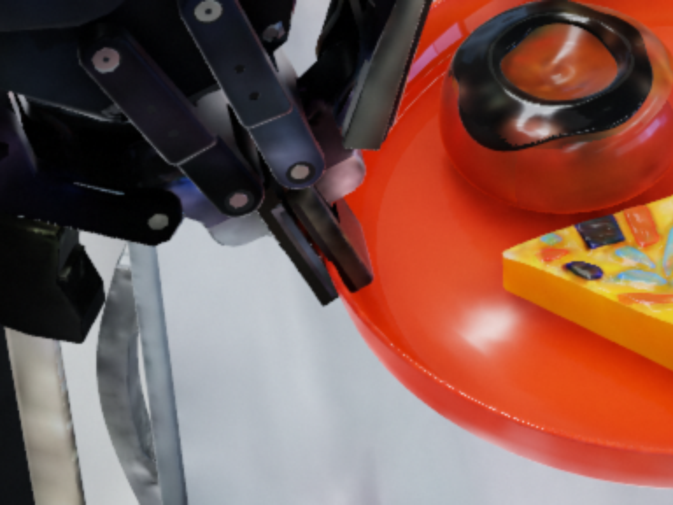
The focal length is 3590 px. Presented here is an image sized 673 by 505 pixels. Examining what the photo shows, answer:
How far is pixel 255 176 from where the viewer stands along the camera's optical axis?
2.644 feet

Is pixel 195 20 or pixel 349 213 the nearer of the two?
pixel 195 20

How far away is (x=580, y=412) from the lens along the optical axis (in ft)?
2.677

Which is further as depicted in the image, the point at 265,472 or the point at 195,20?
the point at 265,472

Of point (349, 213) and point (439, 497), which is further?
point (439, 497)

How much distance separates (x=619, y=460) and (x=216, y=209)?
4.30 inches

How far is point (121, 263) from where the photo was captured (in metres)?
1.164

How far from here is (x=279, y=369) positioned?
1.133 metres

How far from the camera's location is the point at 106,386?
3.959 ft

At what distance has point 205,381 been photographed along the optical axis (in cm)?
114.7

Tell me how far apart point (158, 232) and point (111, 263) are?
129.9 cm

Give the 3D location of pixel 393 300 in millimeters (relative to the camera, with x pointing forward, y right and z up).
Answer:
(846, 13, -11)

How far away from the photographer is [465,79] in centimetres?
86.4

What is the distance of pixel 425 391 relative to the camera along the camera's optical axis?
0.808m

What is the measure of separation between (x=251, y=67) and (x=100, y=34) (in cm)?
3.4

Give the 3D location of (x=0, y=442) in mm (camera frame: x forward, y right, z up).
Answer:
(1471, -138, -78)

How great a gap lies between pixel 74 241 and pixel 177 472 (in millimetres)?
84
